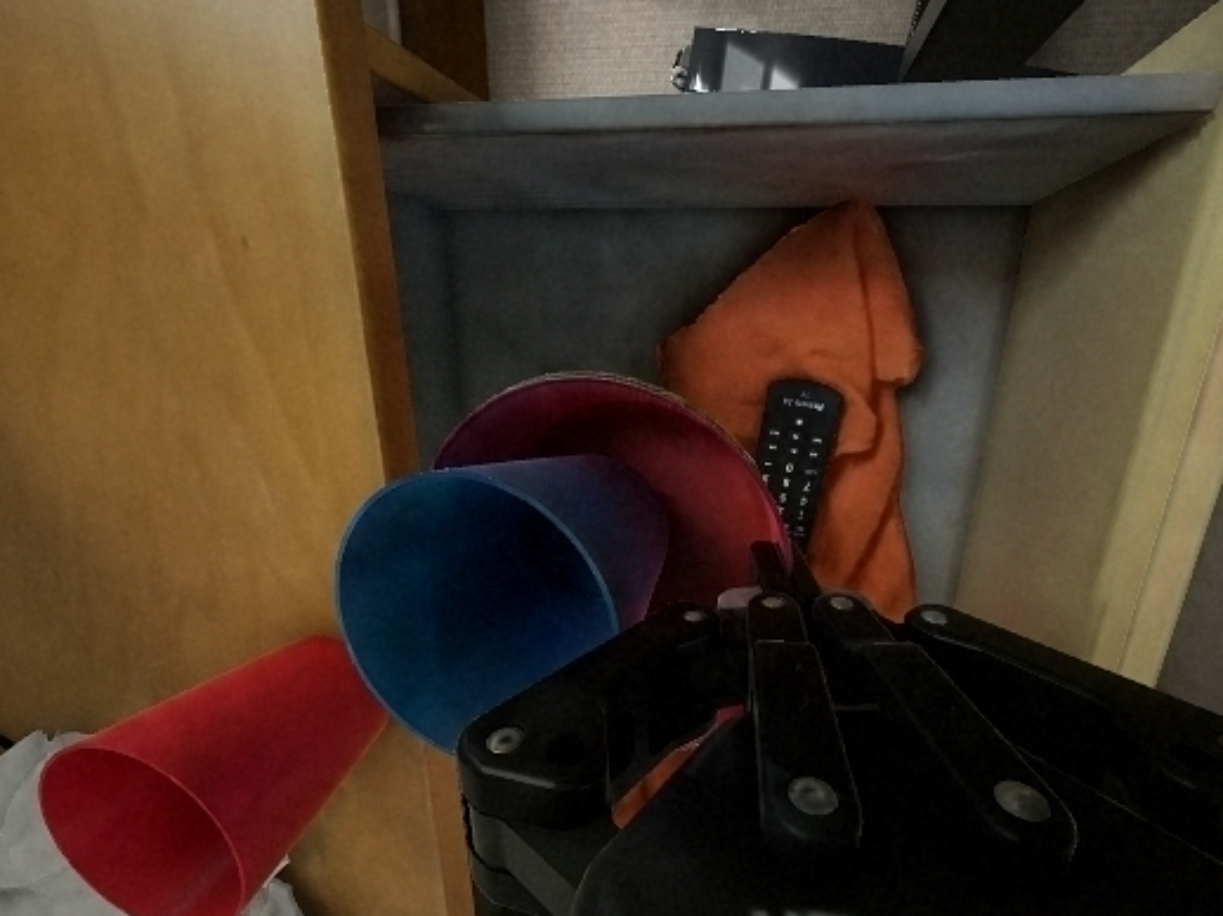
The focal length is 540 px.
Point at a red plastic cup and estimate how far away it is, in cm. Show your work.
Position in the image: (267, 763)
Edges: (181, 693), (269, 878)
Span in the image = √((269 - 181)² + (878 - 693)²) = 205 px
Physical span ≈ 6.9 cm
Depth = focal length · physical span / span in the image = 540 · 6.9 / 205 = 18.2 cm
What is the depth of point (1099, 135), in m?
0.222
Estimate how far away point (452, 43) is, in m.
0.842
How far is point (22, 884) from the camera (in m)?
0.270
